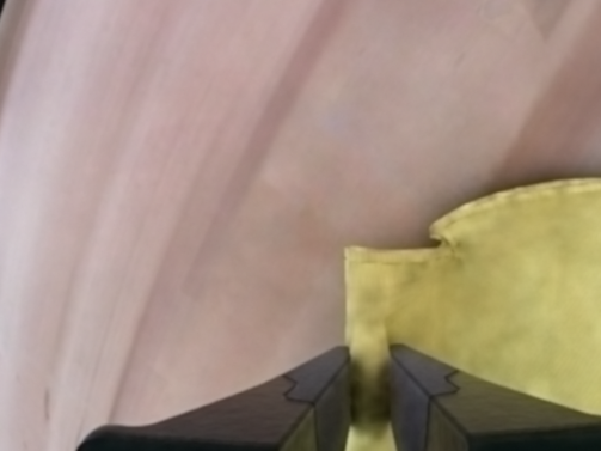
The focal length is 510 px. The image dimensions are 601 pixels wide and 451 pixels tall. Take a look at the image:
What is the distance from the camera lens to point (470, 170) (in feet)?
0.492

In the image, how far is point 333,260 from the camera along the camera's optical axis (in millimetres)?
171

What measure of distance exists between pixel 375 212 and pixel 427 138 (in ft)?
0.096

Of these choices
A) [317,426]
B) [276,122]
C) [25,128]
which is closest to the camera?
[317,426]

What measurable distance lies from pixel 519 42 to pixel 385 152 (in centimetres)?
5.4

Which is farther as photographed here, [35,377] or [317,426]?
[35,377]

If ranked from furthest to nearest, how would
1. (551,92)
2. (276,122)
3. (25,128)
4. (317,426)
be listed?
(25,128), (276,122), (551,92), (317,426)

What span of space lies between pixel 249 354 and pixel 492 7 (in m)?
0.150

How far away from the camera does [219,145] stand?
174 millimetres

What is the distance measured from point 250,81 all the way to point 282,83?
0.011 meters

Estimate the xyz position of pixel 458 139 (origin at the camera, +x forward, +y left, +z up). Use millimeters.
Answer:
(149, -48, 27)

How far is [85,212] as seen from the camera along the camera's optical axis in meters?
0.200

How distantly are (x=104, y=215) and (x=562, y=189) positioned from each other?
16.8cm

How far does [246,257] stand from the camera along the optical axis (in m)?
0.181

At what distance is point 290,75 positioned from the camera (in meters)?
0.160

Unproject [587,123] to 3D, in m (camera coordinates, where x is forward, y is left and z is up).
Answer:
(0.135, -0.086, 0.032)

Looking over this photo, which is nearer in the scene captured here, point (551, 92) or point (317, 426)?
point (317, 426)

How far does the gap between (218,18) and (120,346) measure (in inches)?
5.59

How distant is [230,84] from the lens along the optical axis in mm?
167

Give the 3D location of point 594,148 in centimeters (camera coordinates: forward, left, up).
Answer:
(13.6, -8.9, 2.4)

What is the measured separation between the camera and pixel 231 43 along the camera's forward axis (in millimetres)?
164

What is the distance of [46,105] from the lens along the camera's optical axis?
194 mm

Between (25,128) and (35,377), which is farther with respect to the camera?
(35,377)
